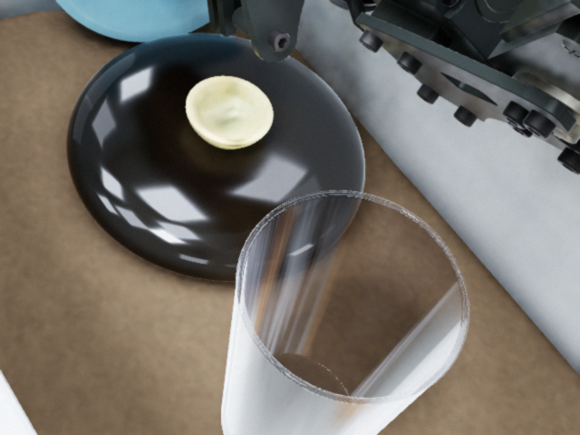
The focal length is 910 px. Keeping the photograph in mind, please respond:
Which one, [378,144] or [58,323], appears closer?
[58,323]

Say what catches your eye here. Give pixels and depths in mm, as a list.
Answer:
- clear cup (313, 270): 206 mm

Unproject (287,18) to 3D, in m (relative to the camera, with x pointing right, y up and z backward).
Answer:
(-0.001, 0.052, -0.239)

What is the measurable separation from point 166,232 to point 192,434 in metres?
0.053

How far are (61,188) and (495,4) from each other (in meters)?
0.140

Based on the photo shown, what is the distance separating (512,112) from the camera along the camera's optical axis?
0.466 ft

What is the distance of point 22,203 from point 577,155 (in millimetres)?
158

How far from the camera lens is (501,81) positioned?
0.457ft

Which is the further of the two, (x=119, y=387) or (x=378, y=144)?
(x=378, y=144)

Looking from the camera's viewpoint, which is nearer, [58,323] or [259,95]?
[58,323]

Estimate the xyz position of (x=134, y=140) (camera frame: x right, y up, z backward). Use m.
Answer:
(-0.043, 0.021, -0.252)

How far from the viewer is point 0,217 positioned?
24.6cm

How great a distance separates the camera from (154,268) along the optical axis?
0.248 m

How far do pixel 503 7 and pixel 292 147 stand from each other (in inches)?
4.19

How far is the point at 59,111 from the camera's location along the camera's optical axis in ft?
0.883

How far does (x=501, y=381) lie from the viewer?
247 mm

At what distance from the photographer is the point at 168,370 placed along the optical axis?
0.233 m

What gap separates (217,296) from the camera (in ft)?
0.809
